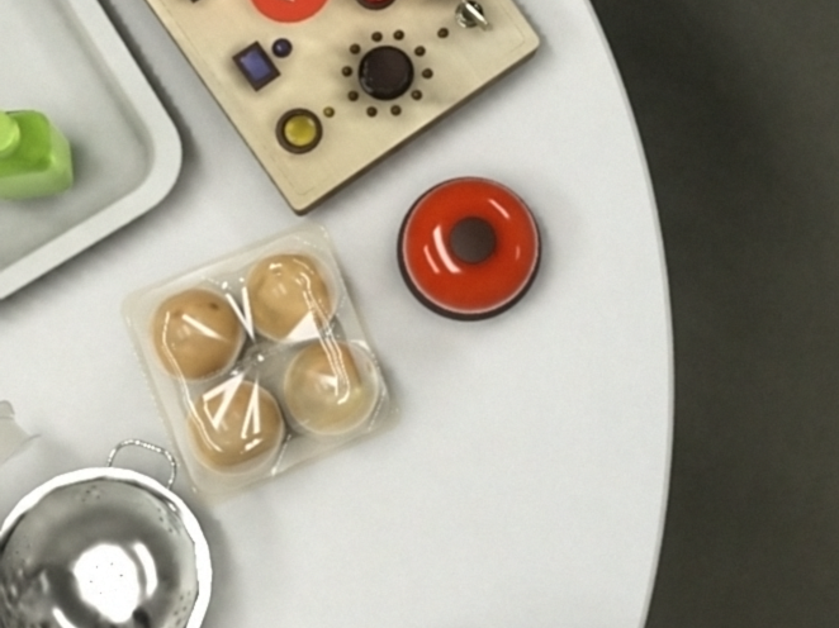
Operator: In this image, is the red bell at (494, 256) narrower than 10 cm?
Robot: Yes.
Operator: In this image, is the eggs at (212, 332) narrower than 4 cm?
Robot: No.
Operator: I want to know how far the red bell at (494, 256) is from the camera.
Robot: From where the picture was taken, the red bell at (494, 256) is about 110.8 cm away.
